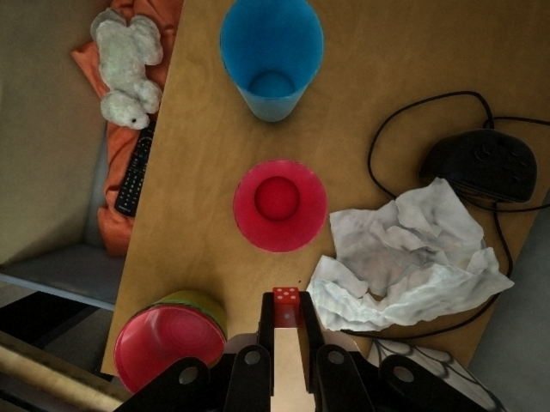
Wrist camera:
**Question:** whether the red dice at (286, 305) is farther from the viewer than the blue cup at (263, 69)
Yes or no?
**Answer:** no

**Question:** what depth is the white crumpled tissues at (439, 263) at
(Unit: millimeters) Reply in plain English.
**Answer:** The depth is 162 mm.

**Question:** In terms of distance from the camera, does the orange cloth at (113, 239) exceed the white plush toy at (122, 78)? Yes or no?
**Answer:** yes

